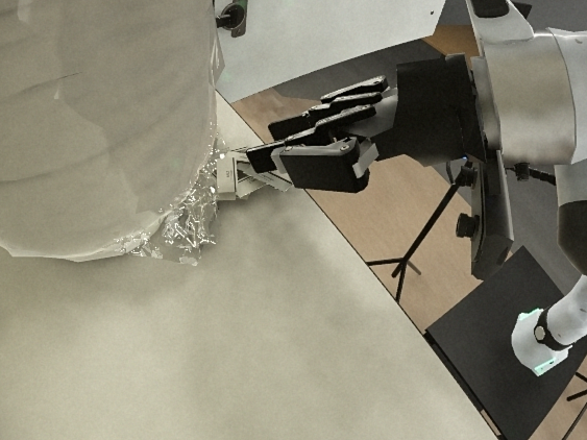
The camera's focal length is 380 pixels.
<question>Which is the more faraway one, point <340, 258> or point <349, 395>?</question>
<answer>Point <340, 258></answer>
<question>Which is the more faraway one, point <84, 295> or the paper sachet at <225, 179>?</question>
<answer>The paper sachet at <225, 179></answer>
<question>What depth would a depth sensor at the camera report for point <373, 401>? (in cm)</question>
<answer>23.2 cm</answer>
